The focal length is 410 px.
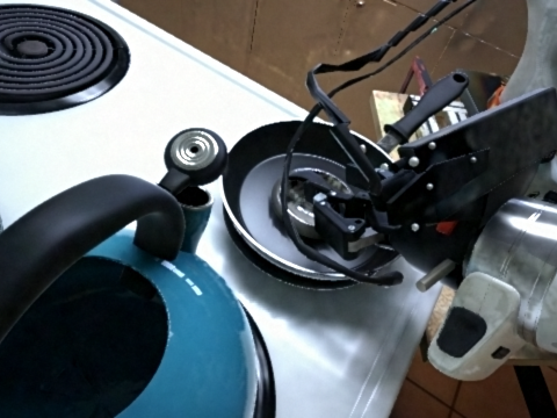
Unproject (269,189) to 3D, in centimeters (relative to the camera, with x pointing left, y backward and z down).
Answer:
(0.9, -44.2, -2.1)

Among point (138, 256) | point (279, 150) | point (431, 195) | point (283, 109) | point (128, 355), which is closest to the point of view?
point (431, 195)

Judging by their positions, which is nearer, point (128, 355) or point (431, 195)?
point (431, 195)

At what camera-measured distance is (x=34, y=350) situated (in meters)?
0.303

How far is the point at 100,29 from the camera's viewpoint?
59.9 cm

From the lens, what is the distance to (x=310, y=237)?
1.316 feet

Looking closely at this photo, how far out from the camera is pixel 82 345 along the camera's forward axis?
31.0 cm

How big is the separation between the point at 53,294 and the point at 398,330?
0.952 ft

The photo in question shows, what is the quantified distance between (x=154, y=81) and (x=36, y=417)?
40.5cm

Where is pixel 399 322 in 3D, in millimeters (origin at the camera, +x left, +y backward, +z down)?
(-114, -379, 106)

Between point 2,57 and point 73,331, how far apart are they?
376mm

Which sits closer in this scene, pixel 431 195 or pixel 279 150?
pixel 431 195

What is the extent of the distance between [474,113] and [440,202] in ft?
2.427

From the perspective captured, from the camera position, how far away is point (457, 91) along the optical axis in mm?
490

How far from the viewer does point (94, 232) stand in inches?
6.22

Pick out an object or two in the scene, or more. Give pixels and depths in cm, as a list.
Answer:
- stove burner coil (31, 20): 56.4 cm

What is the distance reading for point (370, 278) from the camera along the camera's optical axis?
0.237 m

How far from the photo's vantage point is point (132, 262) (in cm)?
23.9
